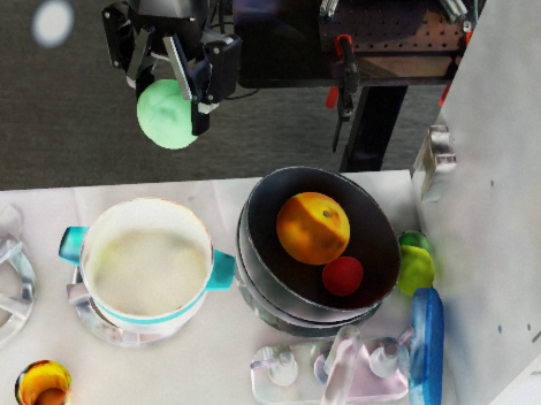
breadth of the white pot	0.129 m
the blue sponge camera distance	0.793 m
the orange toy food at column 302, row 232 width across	0.075 m
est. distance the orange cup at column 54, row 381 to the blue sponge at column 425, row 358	0.351 m
